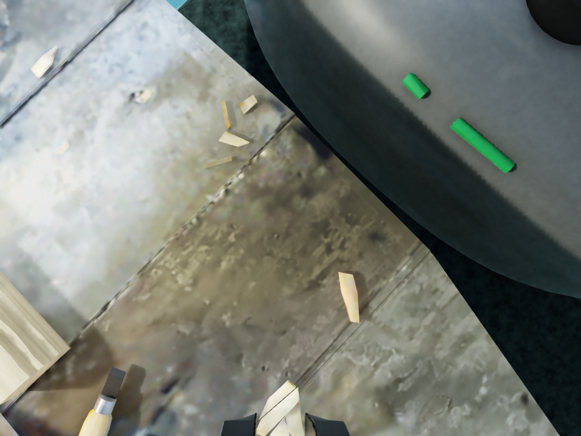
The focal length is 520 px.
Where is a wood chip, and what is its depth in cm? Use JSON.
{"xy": [46, 58], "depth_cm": 25.9}
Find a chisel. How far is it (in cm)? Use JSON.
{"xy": [108, 399], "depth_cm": 24.3}
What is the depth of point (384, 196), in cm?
53.1
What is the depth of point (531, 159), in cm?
29.3
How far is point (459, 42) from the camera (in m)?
0.28
